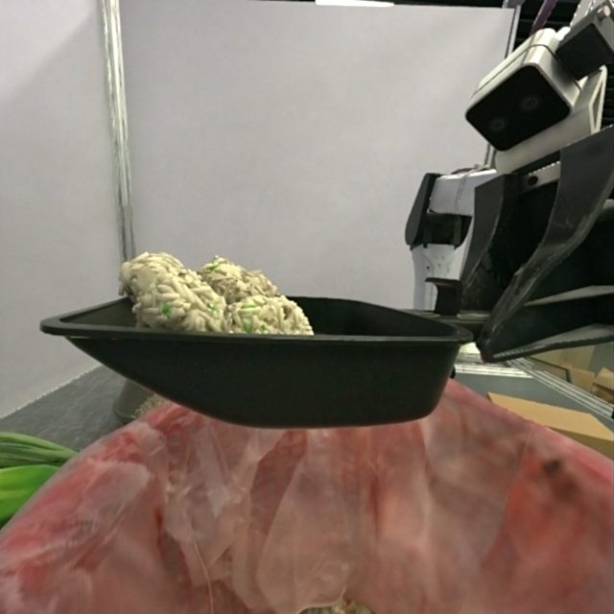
the black litter scoop at 249,380 / pixel 313,303 distance:
10 cm.
nearer item, pixel 161,470 vs pixel 289,460:
Pixel 161,470.
range pixel 289,460 to pixel 49,507:
13 cm.
